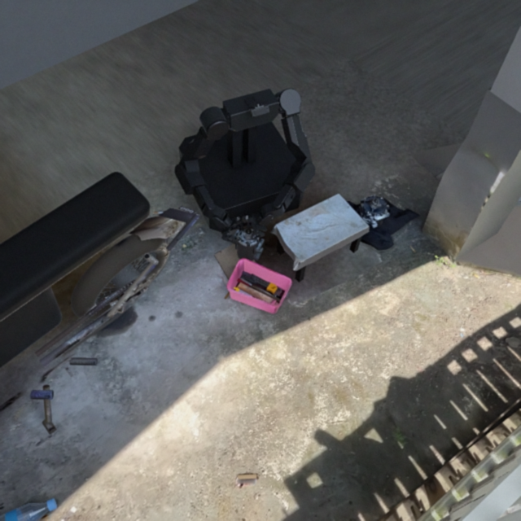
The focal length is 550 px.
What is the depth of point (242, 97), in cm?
275.6
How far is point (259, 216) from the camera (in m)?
2.837
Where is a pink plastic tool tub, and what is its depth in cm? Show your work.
Position in the image: (247, 266)
Edges: (231, 275), (284, 298)
Apparent size = √((284 − 231)² + (298 − 275)²) = 58 px
Physical size ≈ 30.8 cm
Depth = focal length × physical size / apparent size = 550 × 30.8 / 58 = 292.1 cm
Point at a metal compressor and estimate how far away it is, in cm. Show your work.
Position in the image: (378, 207)
Edges: (365, 198), (382, 221)
Apparent size = √((382 − 365)² + (221 − 198)²) = 29 px
Physical size ≈ 16.3 cm
Depth = focal length × physical size / apparent size = 550 × 16.3 / 29 = 309.1 cm
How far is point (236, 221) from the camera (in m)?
2.933
